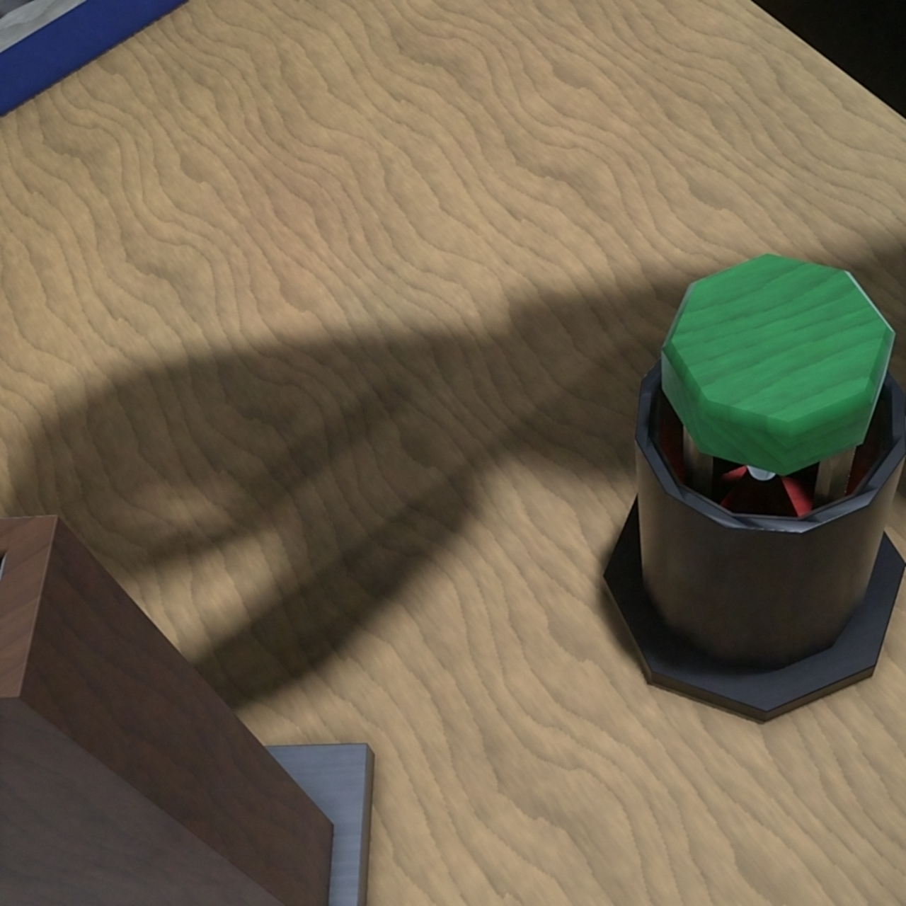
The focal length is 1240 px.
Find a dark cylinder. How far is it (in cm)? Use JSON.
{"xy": [684, 572], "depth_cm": 23.4}
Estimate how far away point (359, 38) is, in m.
0.393
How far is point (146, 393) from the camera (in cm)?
33.1
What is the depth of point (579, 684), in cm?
27.0
